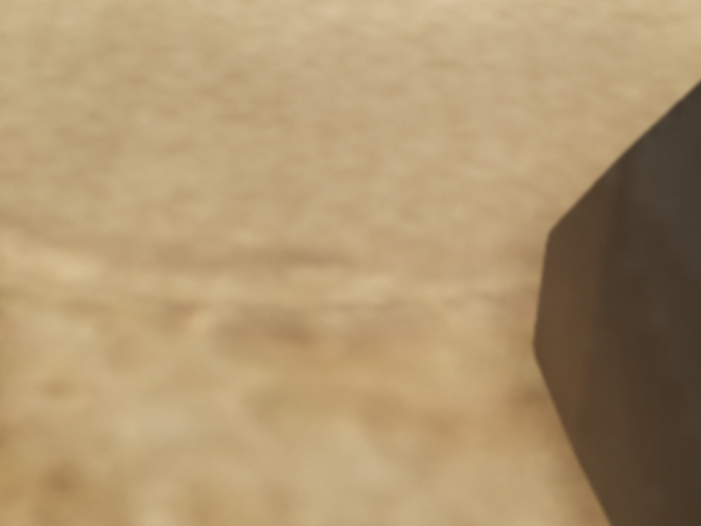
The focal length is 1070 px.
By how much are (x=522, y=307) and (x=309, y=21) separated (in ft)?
0.156

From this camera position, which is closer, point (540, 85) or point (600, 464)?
point (600, 464)

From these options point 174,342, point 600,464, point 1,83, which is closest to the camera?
point 600,464

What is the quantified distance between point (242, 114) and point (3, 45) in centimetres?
3.1

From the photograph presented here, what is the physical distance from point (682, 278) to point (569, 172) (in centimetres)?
5.3

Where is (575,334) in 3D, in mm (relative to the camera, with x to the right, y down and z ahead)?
(17, 5, 81)

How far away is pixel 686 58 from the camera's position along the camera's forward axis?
129 mm

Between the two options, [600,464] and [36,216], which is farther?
[36,216]

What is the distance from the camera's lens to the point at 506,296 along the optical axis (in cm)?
10.4

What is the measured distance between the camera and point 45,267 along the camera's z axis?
0.102 metres

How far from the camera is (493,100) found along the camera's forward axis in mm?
122

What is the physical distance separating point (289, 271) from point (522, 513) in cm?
3.2

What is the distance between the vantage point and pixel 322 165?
0.373 ft

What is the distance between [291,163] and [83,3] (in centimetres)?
3.8

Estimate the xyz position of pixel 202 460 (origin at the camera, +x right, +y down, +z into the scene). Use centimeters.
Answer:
(-1.2, 1.7, 9.0)

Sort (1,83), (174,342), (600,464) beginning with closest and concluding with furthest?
(600,464)
(174,342)
(1,83)

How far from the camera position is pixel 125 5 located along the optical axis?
0.130 m

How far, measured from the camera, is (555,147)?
0.385 feet

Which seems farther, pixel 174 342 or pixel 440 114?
pixel 440 114

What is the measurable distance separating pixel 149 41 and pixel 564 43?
0.049m

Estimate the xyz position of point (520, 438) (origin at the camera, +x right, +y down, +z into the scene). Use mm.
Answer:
(14, 15, 93)

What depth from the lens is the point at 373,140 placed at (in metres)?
0.116

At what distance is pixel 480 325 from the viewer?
0.332ft
